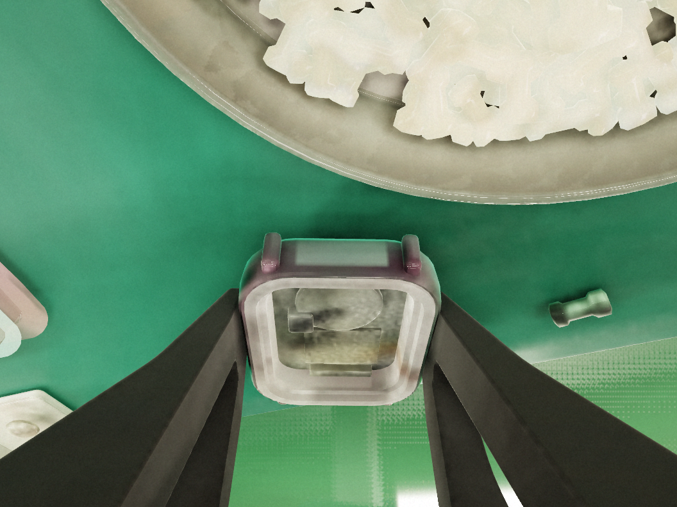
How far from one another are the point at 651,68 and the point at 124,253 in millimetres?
98

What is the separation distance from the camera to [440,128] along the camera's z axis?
0.080 metres

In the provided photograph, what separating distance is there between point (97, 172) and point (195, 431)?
52 millimetres

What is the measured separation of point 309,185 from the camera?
0.103 m

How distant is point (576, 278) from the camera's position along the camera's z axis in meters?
0.124

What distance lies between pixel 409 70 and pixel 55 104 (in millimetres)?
57

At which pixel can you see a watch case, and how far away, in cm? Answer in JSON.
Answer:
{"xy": [313, 341], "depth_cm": 11.4}

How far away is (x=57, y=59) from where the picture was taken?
0.084m

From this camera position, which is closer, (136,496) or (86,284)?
(136,496)

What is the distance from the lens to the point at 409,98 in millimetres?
79

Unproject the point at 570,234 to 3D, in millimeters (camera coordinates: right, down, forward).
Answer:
(47, -4, 113)

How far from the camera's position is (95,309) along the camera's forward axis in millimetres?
129

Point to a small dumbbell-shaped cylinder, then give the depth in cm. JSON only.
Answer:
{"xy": [585, 305], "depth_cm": 12.5}

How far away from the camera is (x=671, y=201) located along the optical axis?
0.352 feet

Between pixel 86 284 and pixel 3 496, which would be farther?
pixel 86 284

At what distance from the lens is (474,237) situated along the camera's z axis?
11.4 centimetres

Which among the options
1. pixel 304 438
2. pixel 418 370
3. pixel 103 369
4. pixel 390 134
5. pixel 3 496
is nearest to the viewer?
pixel 3 496

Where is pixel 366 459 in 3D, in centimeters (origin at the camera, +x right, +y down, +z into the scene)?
(1.0, 7.2, 19.7)
